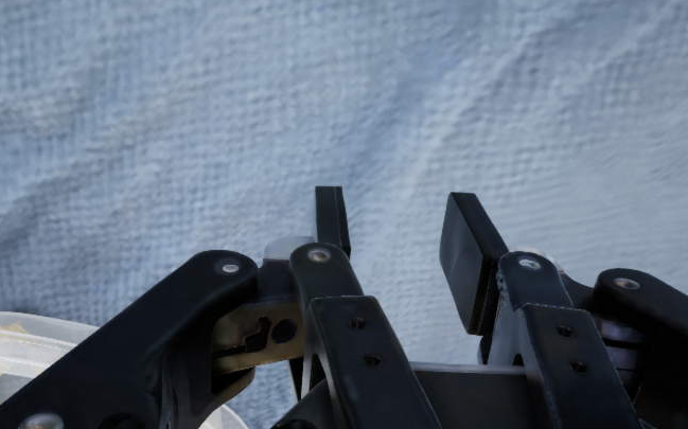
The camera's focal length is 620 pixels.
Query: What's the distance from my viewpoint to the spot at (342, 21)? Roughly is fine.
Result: 22 centimetres
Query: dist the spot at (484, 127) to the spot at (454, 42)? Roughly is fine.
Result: 4 centimetres
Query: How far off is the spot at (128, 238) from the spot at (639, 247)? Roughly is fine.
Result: 22 centimetres
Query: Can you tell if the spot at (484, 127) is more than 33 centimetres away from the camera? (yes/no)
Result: no
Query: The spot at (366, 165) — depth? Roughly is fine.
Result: 24 centimetres
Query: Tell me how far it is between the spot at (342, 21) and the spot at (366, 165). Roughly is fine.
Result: 6 centimetres
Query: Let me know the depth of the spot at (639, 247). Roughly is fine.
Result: 27 centimetres
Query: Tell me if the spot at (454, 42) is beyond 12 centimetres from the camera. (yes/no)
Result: yes
